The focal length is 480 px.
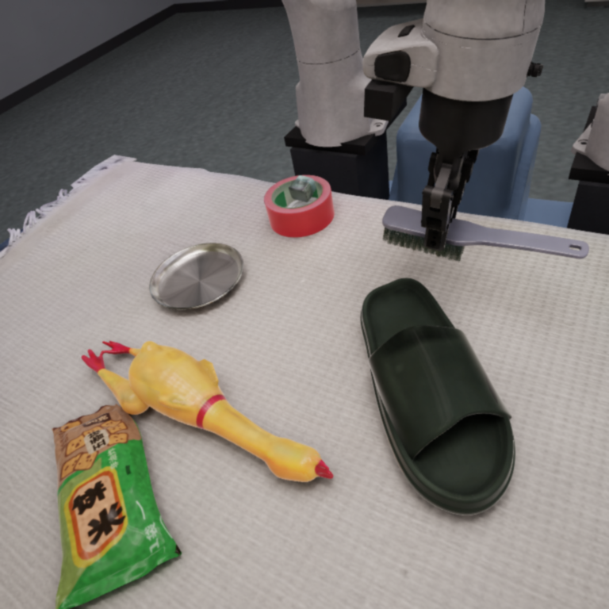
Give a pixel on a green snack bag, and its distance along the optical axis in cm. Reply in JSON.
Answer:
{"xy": [133, 527], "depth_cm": 42.3}

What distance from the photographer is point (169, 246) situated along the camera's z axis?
30.07 inches

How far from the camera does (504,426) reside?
430 mm

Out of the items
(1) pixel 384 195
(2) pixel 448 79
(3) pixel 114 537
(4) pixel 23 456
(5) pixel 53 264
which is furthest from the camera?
(1) pixel 384 195

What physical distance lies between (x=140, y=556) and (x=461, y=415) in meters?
0.301

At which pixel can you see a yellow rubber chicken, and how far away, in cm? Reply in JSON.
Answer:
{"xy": [158, 381], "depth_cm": 49.1}

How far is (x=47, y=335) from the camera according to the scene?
665 millimetres

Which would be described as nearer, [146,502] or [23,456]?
[146,502]

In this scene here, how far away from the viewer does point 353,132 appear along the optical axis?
0.866m

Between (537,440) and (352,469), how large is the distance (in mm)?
174

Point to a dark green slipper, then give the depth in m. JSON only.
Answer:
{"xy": [434, 408], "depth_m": 0.415}

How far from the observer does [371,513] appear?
425 mm

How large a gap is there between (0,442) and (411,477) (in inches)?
18.01

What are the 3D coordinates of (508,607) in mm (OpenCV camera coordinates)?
(153, 227, 360)

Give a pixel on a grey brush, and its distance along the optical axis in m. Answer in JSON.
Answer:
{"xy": [404, 224], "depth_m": 0.532}

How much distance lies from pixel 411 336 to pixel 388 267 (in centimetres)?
21.0

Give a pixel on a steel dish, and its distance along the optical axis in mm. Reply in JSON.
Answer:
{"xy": [223, 268], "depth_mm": 698}

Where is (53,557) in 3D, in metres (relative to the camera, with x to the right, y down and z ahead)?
(-0.231, 0.233, 0.442)

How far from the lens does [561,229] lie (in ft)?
2.082

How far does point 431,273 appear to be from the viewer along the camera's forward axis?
0.622 meters

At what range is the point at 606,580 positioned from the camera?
1.189ft

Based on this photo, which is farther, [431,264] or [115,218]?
[115,218]
